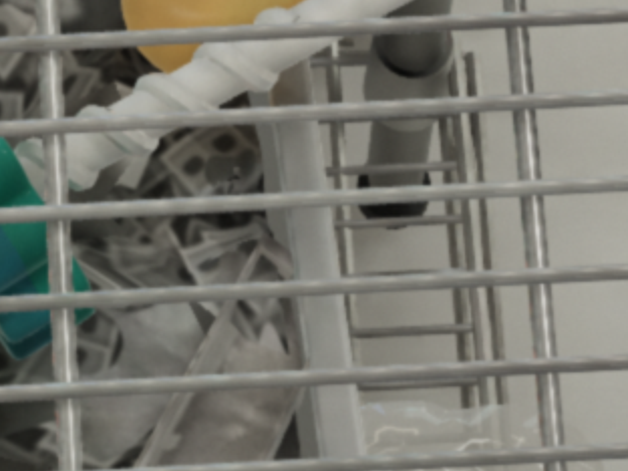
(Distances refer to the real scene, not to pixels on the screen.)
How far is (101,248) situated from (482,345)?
0.177m

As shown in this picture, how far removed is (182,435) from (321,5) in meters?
0.142

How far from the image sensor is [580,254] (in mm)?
1796

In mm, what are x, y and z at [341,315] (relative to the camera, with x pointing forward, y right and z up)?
(1491, 9, -25)

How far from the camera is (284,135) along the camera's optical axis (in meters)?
1.512

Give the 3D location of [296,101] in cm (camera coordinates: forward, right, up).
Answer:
(151.6, -0.5, 4.3)

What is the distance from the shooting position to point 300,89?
4.979 ft

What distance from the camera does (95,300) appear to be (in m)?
1.009

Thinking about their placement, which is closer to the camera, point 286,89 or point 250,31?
point 250,31

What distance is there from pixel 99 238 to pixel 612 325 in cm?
32.9

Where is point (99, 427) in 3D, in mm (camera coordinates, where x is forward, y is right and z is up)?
(1492, -68, -61)

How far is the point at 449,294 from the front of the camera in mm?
1789

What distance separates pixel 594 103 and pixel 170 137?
0.511 metres

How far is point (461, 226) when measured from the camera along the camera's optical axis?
1681 mm

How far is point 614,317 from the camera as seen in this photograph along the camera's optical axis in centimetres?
178.8

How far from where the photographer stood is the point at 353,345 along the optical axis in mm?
1636

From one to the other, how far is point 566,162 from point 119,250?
338 millimetres

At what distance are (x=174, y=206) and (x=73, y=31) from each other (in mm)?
529

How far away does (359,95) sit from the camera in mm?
1817
